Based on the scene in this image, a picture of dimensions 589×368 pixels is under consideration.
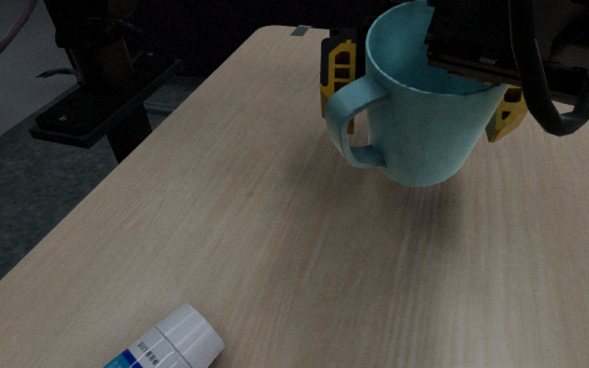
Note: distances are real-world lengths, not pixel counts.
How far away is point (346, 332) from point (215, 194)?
0.179m

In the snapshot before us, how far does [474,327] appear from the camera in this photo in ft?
0.907

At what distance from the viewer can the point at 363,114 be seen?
481 millimetres

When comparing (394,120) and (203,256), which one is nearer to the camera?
(394,120)

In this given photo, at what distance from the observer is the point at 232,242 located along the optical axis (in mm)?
342

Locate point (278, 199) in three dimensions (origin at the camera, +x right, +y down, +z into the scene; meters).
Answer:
(-0.015, 0.014, 0.379)

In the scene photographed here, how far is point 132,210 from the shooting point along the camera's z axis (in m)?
0.376

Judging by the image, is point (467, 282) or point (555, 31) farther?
point (467, 282)

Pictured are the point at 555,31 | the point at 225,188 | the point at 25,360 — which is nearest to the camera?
the point at 555,31

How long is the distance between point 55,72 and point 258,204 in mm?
393

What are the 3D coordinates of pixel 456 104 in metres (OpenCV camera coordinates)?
(0.087, -0.043, 0.222)

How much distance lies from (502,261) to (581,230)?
8.0 centimetres

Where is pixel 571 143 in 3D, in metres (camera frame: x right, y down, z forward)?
(0.283, -0.042, 0.423)

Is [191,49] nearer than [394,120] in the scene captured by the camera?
No

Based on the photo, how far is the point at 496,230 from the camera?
1.114ft

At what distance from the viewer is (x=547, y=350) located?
0.263m

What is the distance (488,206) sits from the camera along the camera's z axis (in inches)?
14.19

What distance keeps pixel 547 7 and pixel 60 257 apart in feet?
1.183

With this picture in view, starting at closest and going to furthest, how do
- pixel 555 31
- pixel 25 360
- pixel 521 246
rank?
pixel 555 31, pixel 25 360, pixel 521 246

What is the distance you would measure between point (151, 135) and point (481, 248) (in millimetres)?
356

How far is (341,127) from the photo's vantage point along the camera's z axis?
242 millimetres

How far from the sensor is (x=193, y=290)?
0.308 metres

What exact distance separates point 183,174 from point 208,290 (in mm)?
145
